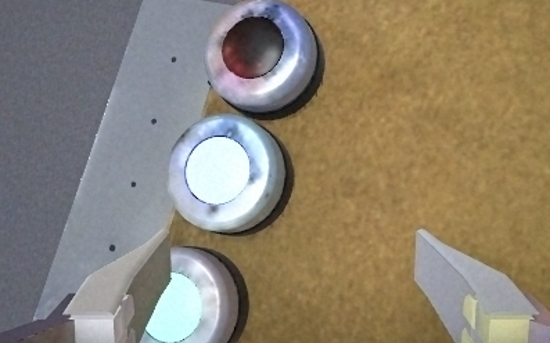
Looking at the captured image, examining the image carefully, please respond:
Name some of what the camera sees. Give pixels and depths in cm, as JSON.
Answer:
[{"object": "dark red button lens", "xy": [247, 51], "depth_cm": 35.0}]

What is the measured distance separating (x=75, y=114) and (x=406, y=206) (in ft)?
5.65

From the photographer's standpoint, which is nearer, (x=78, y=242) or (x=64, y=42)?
(x=78, y=242)

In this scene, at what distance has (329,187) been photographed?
364 millimetres

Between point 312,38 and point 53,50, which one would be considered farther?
point 53,50

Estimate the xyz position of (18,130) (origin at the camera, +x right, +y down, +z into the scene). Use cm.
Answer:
(-83.6, -13.3, 195.9)

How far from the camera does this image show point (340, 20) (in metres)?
0.38

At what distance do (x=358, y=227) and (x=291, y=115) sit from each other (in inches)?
3.23

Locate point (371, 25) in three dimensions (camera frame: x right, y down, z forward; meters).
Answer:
(0.060, -0.091, 0.372)

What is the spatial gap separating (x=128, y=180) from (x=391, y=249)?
609 mm

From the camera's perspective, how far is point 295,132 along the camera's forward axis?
0.38 m

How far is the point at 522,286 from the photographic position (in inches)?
12.71

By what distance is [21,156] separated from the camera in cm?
193.9

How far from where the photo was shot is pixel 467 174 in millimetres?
340

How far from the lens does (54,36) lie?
1978mm

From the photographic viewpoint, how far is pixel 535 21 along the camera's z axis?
342mm

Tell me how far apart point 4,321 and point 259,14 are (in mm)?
1799

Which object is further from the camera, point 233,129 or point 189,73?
point 189,73
